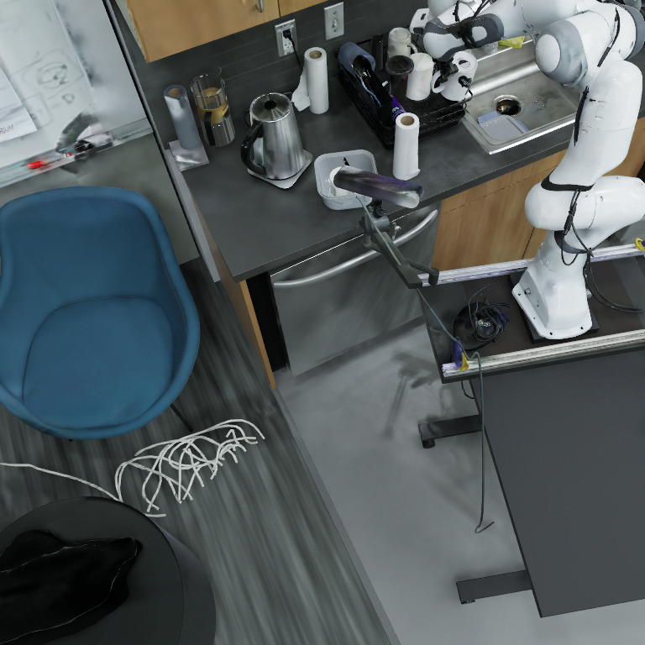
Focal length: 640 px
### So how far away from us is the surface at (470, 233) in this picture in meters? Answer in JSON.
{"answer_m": 2.25}

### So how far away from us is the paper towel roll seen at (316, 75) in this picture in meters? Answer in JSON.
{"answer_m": 1.97}

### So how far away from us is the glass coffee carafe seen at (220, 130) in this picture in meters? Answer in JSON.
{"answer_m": 1.99}

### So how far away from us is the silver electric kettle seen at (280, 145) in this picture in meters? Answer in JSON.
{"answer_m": 1.83}

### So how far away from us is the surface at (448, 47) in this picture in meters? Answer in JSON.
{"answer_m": 1.47}

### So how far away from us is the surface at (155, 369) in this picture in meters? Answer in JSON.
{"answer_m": 2.18}

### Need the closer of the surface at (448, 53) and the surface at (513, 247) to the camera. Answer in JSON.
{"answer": "surface at (448, 53)"}

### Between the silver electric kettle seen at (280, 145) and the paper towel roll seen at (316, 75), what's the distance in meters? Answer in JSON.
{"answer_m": 0.31}

